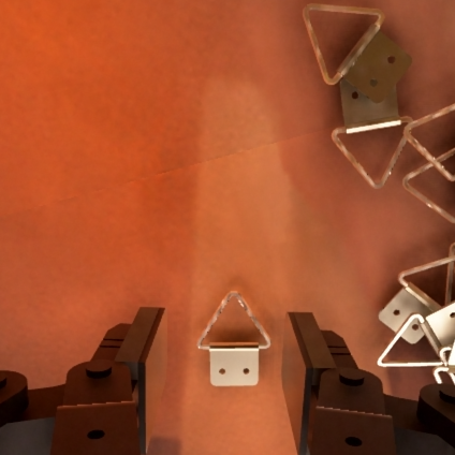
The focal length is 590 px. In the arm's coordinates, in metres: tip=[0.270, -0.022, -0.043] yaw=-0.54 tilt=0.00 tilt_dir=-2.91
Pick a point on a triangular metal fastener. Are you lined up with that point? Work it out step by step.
Triangular metal fastener: at (221, 352)
Going straight down, the gripper lands at: (225, 321)
Offset right in the image: about -0.001 m
Offset up in the image: about -0.009 m
Image right, in the arm's axes = (cos(yaw), sin(yaw)) = (cos(-0.54), sin(-0.54)) = (0.858, -0.514)
Image up, in the arm's axes = (-sin(yaw), cos(yaw)) = (0.514, 0.858)
Move = offset right * image right + offset up * image up = -0.001 * (0.858, -0.514) + (-0.009) * (0.514, 0.858) = (-0.005, -0.007) m
Target = tip + move = (0.270, -0.022) + (-0.005, -0.007) = (0.265, -0.029) m
Length of the move = sqrt((-0.005)^2 + (-0.007)^2) = 0.009 m
Lined up (within 0.02 m)? 0.009 < 0.02, so yes
